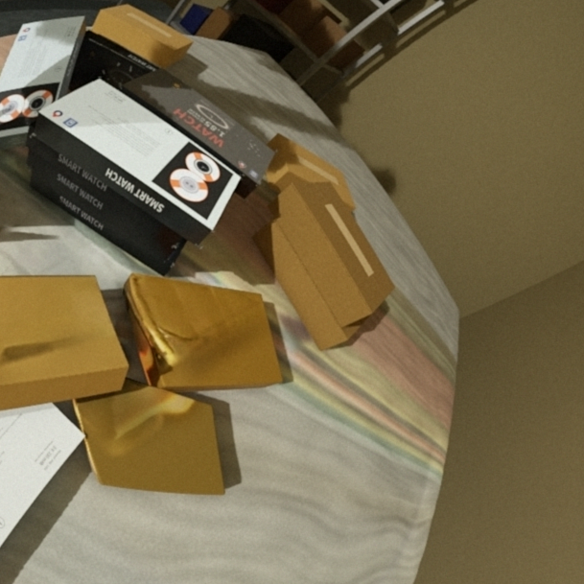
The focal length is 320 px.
- What depth does the camera see the brown cardboard box at (360, 290) at in cm? Round it. Say it as you would aloud.
- Forty-one centimetres
- What depth does the camera see the glossy golden-brown package at (218, 340) at in cm? Round it. Say it as you would aloud.
- Thirty-two centimetres
- What depth does the camera see the surface at (274, 269) at in cm? Round it. Say it as you would aloud.
- Forty-seven centimetres
- What depth does the camera see the surface at (160, 231) at in cm? Round it. Say it as you would aloud.
- Twenty-nine centimetres
- What depth does the camera see the watch box at (35, 54) at in cm? Round it. Say it as you would aloud.
- Twenty-two centimetres
